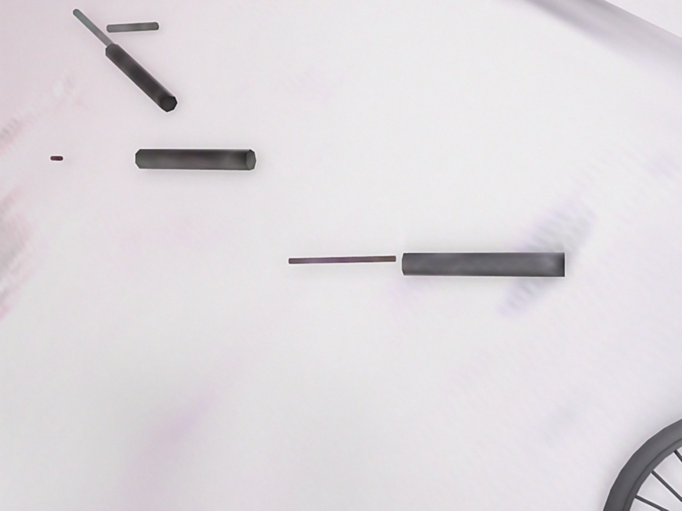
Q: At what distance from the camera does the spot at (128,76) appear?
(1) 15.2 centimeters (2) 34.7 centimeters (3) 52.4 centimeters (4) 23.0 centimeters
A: 4
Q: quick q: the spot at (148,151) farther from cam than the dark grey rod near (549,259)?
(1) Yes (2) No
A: 1
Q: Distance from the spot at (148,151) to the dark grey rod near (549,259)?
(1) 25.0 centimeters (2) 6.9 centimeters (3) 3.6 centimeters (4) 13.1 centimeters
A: 4
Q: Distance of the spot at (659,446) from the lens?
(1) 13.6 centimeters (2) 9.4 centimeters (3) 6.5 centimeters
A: 1
